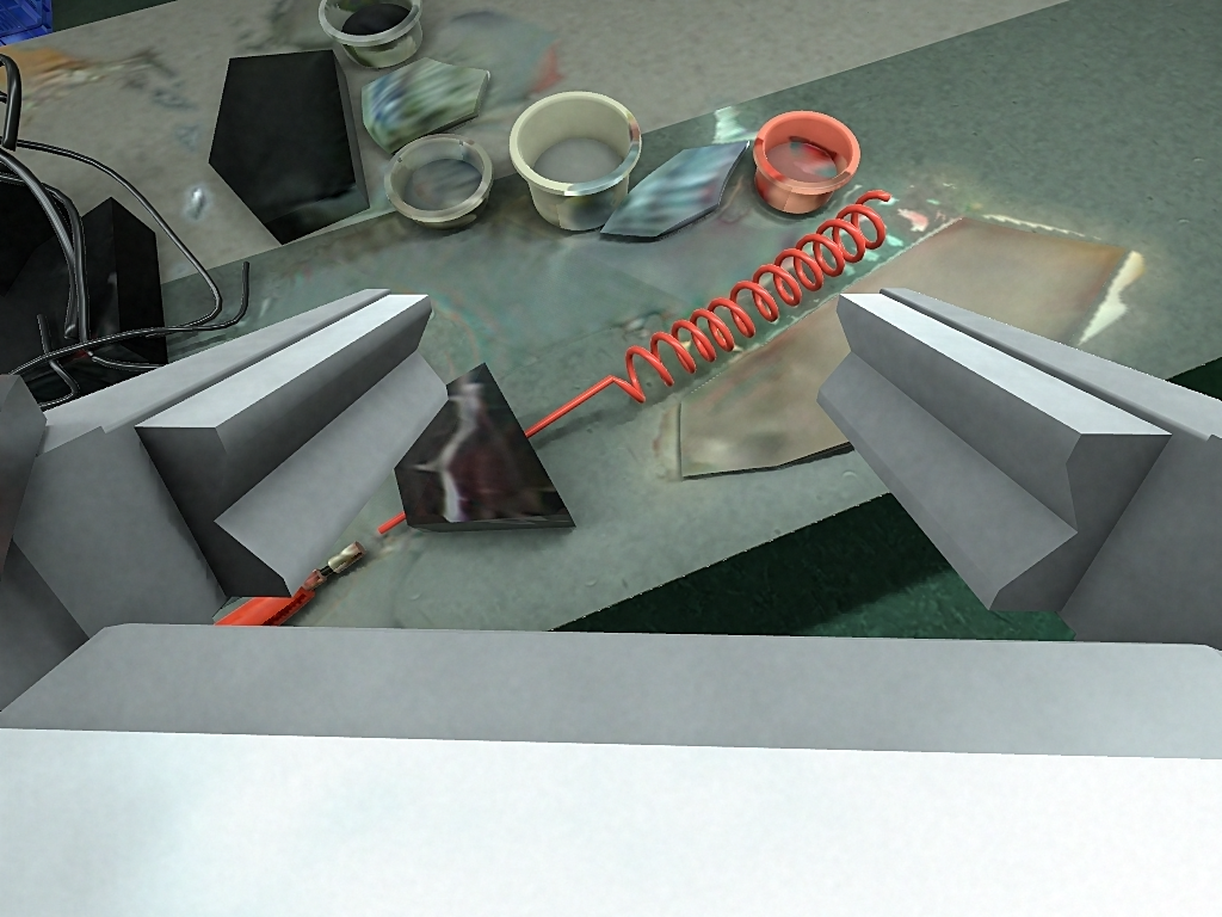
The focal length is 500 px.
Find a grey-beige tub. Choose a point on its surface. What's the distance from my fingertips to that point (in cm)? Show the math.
Where the fingertips would meet: pixel (631, 332), depth ≈ 10.6 cm
Grey-beige tub: pixel (445, 170), depth ≈ 70.8 cm
Ahead = object depth - fingertip depth = 70.8 - 10.6 = 60.2 cm
Right of the fingertips ≈ -24.0 cm
Down from the fingertips ≈ -38.5 cm
Straight-line distance = √(ahead² + right² + down²) = √(60.2² + (-24.0)² + (-38.5)²) = 75.4 cm
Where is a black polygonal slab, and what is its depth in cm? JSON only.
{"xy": [279, 139], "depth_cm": 70.6}
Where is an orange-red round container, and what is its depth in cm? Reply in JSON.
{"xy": [813, 165], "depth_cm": 68.7}
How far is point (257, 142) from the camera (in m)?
0.704
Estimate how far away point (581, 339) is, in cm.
64.4
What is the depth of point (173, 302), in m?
0.673
